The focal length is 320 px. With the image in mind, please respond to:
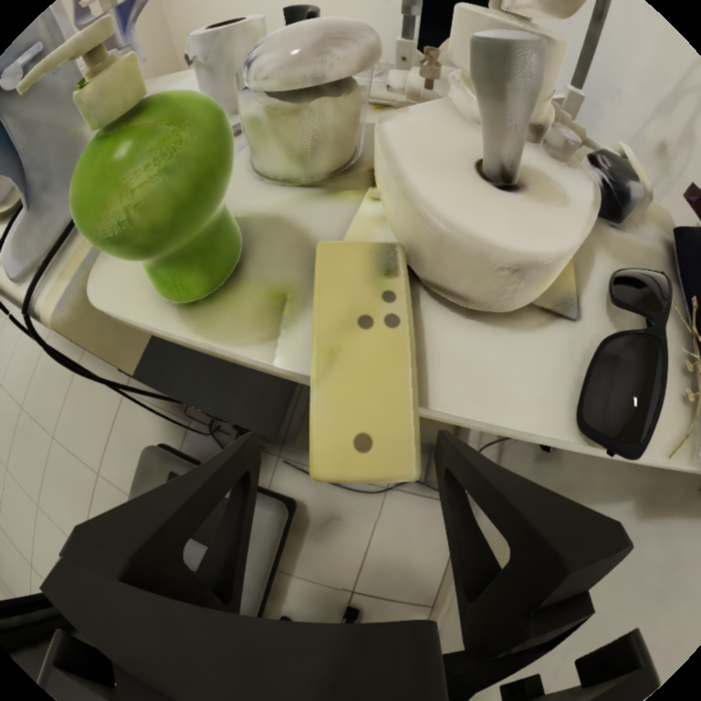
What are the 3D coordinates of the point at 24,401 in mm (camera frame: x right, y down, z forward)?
(-1647, 256, 963)

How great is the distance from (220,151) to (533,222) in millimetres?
136

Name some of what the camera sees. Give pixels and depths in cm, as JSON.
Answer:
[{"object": "green soap pump bottle", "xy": [129, 204], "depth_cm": 8.2}, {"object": "black sunglasses", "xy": [622, 385], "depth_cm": 11.4}, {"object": "domed lid", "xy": [327, 61], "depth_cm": 11.4}, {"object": "white slit lamp", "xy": [490, 150], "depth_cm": 11.6}, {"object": "yellow block", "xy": [378, 314], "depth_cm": 13.1}]

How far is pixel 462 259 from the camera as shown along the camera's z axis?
122 mm

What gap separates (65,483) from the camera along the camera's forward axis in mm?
841

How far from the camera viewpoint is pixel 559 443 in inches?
5.36

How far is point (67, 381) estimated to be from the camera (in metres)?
1.004

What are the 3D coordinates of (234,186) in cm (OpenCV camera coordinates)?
(-8.5, -12.0, 19.8)

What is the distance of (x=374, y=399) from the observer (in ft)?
0.385

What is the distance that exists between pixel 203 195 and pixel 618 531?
156 mm

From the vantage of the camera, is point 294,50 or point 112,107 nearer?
point 112,107

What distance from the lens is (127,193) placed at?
0.260ft

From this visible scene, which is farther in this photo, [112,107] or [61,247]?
[61,247]

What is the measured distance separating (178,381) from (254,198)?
295mm

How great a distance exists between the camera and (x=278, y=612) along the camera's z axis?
2.374 ft

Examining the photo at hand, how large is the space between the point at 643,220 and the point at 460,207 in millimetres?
261

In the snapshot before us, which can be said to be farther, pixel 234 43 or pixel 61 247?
pixel 61 247

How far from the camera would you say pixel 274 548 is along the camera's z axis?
669 millimetres
